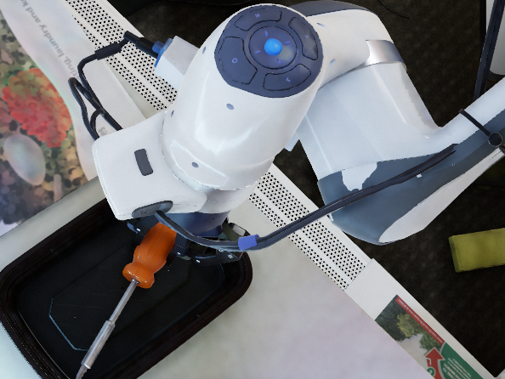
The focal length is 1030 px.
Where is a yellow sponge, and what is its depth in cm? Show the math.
Position in the image: (474, 254)
Endpoints: (477, 232), (483, 267)
Size in pixels = sqrt((483 - 477)**2 + (267 - 232)**2) = 36 px
True size ~ 6.8 cm
Distance from the camera = focal length * true size / size in pixels = 1030 * 6.8 / 36 = 194.6 cm
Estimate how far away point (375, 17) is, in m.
0.771
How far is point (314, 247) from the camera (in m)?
1.239
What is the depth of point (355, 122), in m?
0.726
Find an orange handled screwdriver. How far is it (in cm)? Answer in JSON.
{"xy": [144, 257], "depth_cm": 95.3}
